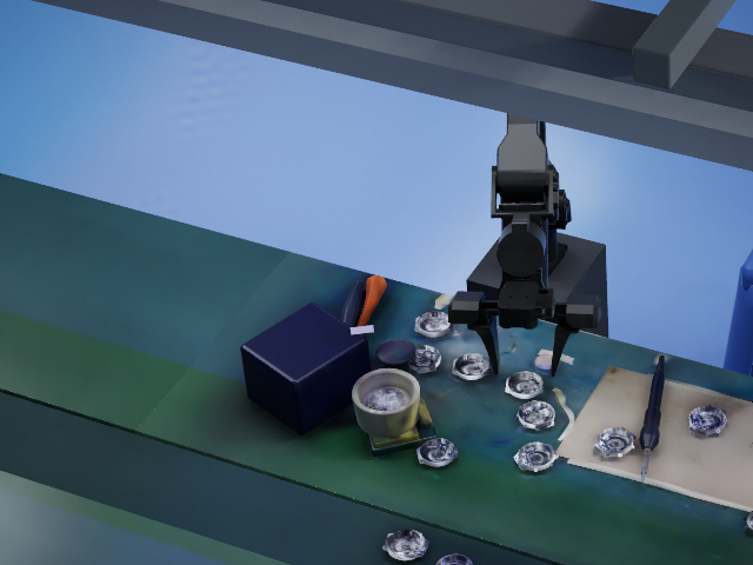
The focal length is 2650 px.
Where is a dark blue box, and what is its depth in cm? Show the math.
Location: (280, 377)
Endpoints: (253, 402), (372, 326)
Span in the image = sqrt((372 - 253)^2 + (402 - 326)^2) = 141 px
Physical span ≈ 18.2 cm
Depth = focal length * physical span / span in the image = 2650 * 18.2 / 141 = 342.1 cm
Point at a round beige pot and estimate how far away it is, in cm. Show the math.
Location: (385, 400)
Endpoints: (352, 403), (420, 403)
Span in the image = 420 - 352 = 68 px
Physical span ≈ 8.2 cm
Depth = focal length * physical span / span in the image = 2650 * 8.2 / 68 = 319.6 cm
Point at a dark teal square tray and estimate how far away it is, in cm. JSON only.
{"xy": [427, 432], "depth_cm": 327.9}
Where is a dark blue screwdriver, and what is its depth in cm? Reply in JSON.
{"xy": [351, 311], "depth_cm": 346.6}
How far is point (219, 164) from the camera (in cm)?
484.2
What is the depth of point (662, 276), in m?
4.486
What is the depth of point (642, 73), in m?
1.922
